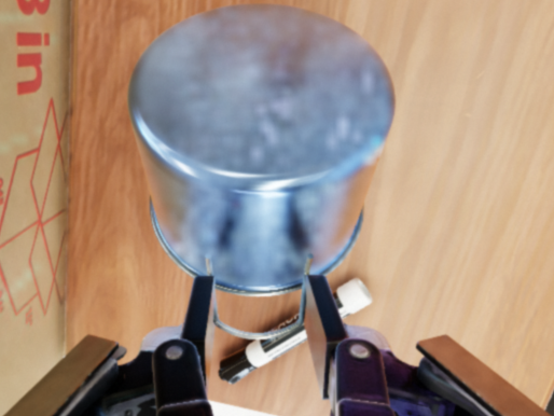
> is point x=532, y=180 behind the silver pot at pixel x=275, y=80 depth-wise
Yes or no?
yes
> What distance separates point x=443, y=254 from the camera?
Somewhere near 29.7cm.
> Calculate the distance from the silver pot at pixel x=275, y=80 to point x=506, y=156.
Close to 18.4cm.
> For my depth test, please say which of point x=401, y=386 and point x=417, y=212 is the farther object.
Looks like point x=417, y=212.
